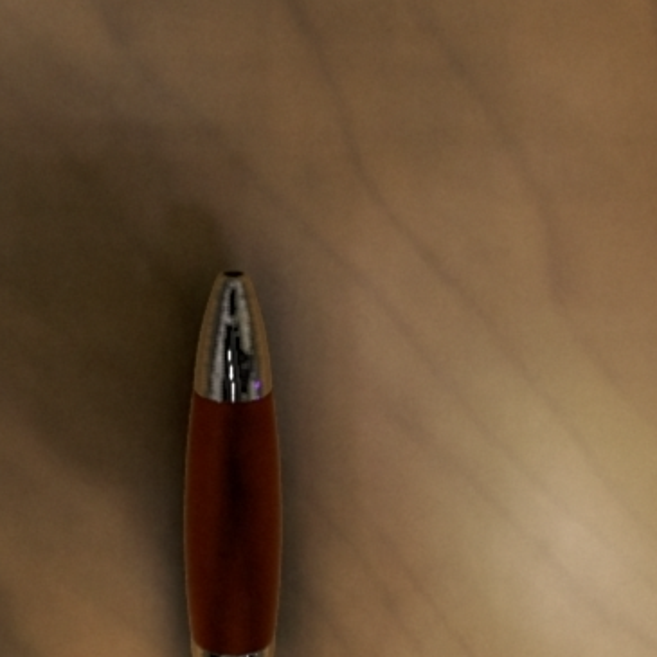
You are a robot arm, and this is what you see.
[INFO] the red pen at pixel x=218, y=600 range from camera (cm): 15
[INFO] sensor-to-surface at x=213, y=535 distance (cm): 14
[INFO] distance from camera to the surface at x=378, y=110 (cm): 14
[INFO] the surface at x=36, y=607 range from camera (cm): 16
